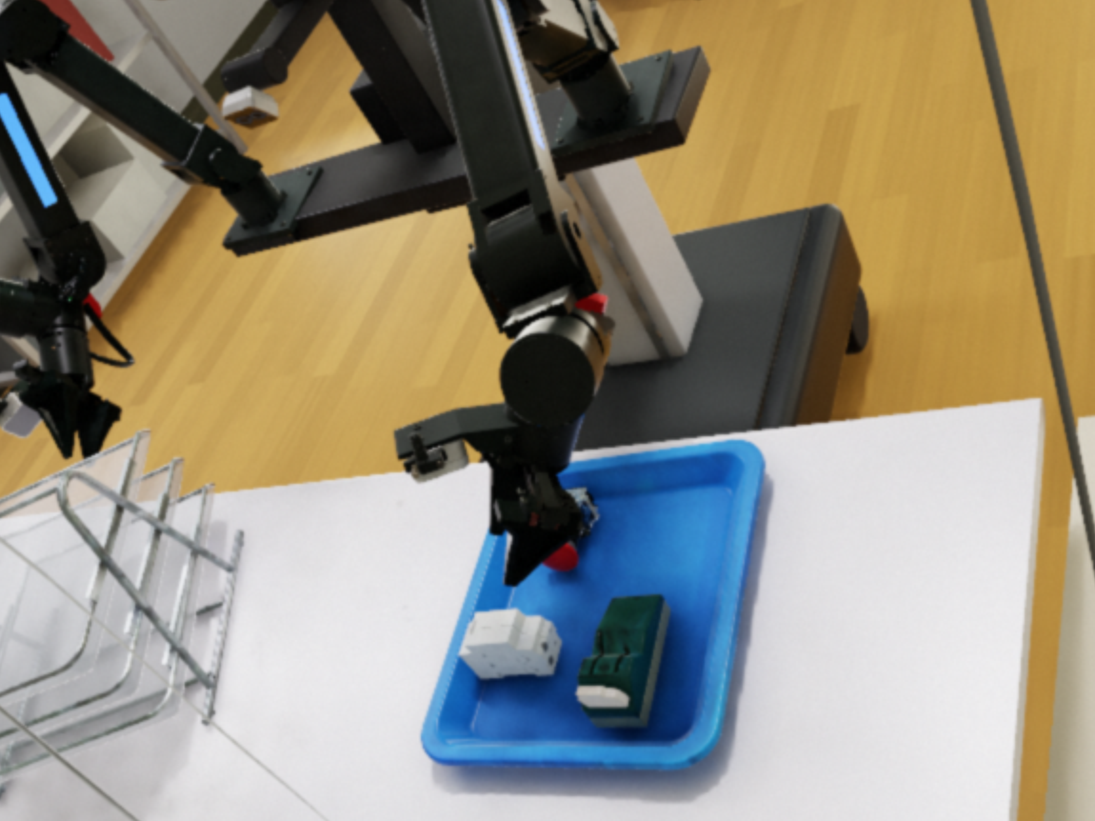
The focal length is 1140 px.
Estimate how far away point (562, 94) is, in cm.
131.9
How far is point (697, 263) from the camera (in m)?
1.895
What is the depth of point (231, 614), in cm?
118.4
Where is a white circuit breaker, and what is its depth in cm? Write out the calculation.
Position in the image: (518, 642)
Opposite edges: (462, 643), (561, 643)
Span in the image = 561 - 462 = 99 px
Actual span ≈ 8.2 cm
Depth = focal length · actual span / span in the image = 1140 · 8.2 / 99 = 94.4 cm
